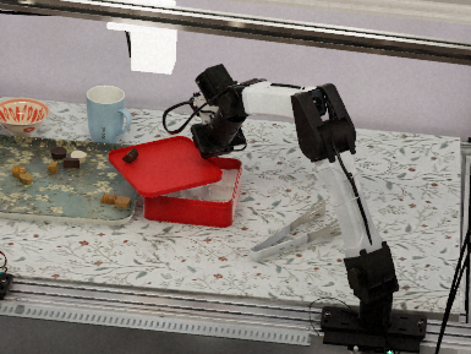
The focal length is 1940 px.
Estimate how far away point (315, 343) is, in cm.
364.3
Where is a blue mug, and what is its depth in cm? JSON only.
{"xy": [108, 118], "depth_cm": 414.8}
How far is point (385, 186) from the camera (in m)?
4.152
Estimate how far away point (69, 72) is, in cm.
435.6
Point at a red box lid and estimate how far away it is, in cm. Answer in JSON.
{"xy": [181, 172], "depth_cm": 394.8}
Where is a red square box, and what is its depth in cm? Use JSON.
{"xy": [166, 212], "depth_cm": 394.5}
